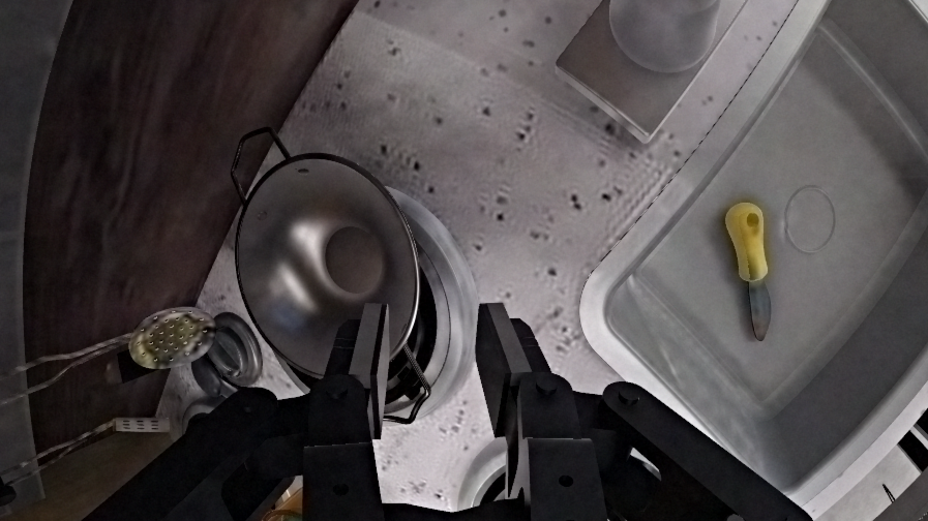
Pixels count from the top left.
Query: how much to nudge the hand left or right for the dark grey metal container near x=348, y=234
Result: Left by 3.6 centimetres
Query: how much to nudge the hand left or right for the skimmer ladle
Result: Left by 11.2 centimetres
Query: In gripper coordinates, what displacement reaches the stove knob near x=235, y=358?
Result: Left by 12.4 centimetres / down by 9.4 centimetres / forward by 11.0 centimetres
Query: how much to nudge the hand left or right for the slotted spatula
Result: Left by 18.2 centimetres
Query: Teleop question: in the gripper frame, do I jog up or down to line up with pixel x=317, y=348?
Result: Down
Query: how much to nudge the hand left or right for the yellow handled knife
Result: Right by 16.9 centimetres
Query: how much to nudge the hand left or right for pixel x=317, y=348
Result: Left by 5.1 centimetres
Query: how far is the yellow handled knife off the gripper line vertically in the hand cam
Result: Up by 1.5 centimetres
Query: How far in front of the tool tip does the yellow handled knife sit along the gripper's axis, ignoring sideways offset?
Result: 5.9 centimetres
